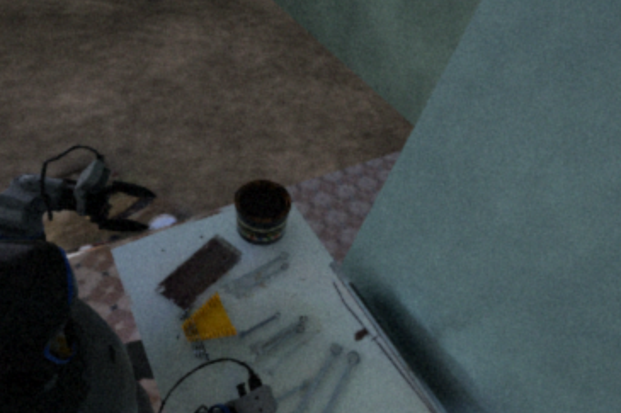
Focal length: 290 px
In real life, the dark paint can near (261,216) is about 19.1 centimetres long.
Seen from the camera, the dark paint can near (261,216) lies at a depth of 78.0 centimetres.
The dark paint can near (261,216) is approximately 13.5 centimetres in width.
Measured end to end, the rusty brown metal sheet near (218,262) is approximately 19.0 centimetres.
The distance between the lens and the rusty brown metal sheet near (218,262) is 78.2 centimetres.
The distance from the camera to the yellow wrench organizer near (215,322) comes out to 69.5 centimetres.
